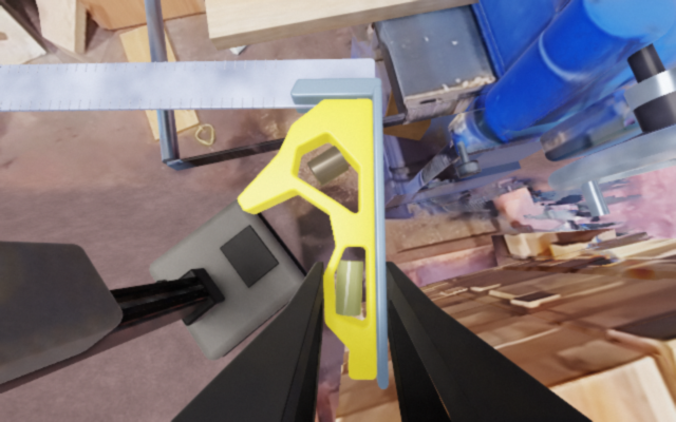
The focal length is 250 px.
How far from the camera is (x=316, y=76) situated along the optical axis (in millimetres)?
119

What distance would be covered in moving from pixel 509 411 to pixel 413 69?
474mm

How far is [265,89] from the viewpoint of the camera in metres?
0.119

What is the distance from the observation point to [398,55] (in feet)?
1.381

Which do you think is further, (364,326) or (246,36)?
(246,36)

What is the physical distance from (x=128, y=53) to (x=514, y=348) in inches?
78.66

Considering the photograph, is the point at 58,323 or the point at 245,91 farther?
the point at 58,323

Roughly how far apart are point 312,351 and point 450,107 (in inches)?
17.77

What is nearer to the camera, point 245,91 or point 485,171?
point 245,91

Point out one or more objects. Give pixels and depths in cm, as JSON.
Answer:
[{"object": "small light wood offcut", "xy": [81, 33], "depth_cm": 126.4}]

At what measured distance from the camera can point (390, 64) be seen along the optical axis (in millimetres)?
441

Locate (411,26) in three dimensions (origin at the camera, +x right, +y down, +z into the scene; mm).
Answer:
(127, -318, 430)

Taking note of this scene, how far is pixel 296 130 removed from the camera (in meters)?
0.110

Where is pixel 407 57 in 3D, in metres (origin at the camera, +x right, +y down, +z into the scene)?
(0.117, -0.259, 0.420)

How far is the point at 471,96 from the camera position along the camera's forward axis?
15.85 inches

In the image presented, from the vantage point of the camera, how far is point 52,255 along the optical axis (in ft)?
1.223

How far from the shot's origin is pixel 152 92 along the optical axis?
121mm

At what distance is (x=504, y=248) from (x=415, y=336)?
29.33 inches
